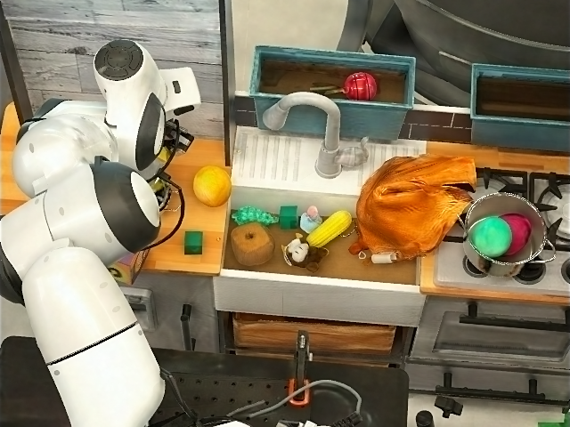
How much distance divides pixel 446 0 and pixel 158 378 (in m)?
1.36

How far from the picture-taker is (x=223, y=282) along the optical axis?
2.29m

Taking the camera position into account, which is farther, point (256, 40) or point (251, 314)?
point (256, 40)

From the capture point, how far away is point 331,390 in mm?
2023

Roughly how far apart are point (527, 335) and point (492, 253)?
32.9 cm

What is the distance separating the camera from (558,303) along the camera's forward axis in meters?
2.25

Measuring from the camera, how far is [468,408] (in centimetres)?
275.5

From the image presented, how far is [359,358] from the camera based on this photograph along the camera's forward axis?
8.454ft

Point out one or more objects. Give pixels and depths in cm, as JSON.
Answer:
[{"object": "faucet", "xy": [282, 107], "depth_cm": 217.8}, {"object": "steel pot", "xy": [478, 213], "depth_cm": 225.0}, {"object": "orange towel", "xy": [409, 229], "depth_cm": 222.7}, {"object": "teal planter", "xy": [533, 120], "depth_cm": 220.0}, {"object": "drawer", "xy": [431, 380], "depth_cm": 264.5}]

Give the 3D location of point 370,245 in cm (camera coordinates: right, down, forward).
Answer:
(14.2, 5.3, 232.9)

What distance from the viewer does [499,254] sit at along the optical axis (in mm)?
2169

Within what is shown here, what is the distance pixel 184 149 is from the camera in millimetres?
2162

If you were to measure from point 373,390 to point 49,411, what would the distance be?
1.541 ft

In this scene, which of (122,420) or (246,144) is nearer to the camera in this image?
(122,420)

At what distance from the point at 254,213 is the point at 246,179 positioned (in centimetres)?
7.1

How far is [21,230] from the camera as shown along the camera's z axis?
5.146 feet

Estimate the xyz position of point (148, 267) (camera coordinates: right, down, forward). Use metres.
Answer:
(-0.222, 0.087, 2.255)

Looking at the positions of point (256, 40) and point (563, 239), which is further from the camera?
point (256, 40)
